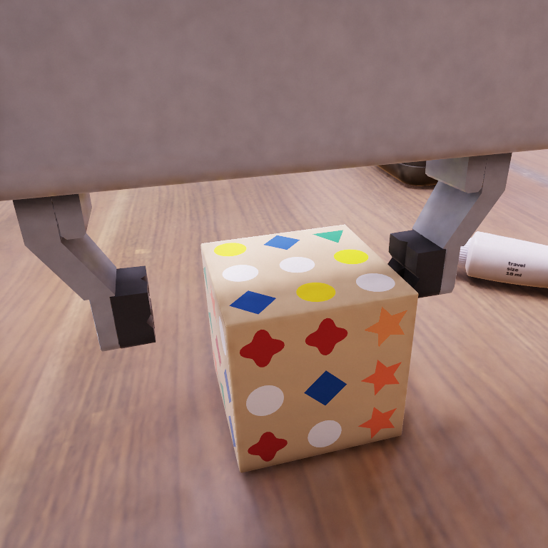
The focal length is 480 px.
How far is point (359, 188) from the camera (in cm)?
40.4
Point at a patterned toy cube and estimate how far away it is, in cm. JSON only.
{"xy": [279, 327], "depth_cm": 13.1}
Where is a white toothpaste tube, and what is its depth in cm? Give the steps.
Location: (496, 249)
Endpoints: (505, 282), (514, 238)
Span in pixels = √((514 − 505)² + (282 − 238)²) = 45 px
Real span ≈ 2.3 cm
Distance from the camera = focal length × real span ÷ span in pixels = 480 × 2.3 ÷ 45 = 24.5 cm
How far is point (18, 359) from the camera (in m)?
0.210
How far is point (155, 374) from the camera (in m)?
0.198
